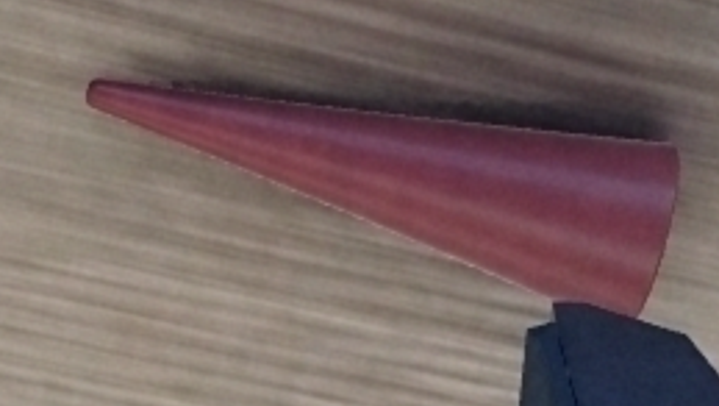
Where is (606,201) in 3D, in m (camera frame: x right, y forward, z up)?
(0.031, 0.260, 0.000)

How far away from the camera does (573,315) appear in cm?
16.1

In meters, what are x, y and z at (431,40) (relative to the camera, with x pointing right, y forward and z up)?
(0.009, 0.268, 0.021)

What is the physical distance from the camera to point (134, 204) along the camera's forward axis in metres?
0.282

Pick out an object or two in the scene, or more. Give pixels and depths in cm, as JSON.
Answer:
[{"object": "red cone", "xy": [587, 243], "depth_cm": 26.0}]

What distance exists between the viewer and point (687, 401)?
15.0 centimetres

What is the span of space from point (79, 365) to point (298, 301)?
0.110 ft

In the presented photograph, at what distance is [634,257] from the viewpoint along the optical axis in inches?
10.22

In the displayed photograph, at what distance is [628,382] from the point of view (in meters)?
0.152

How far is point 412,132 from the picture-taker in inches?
10.44

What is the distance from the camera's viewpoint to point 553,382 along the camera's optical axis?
0.499ft

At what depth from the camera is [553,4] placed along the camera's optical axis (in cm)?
26.6
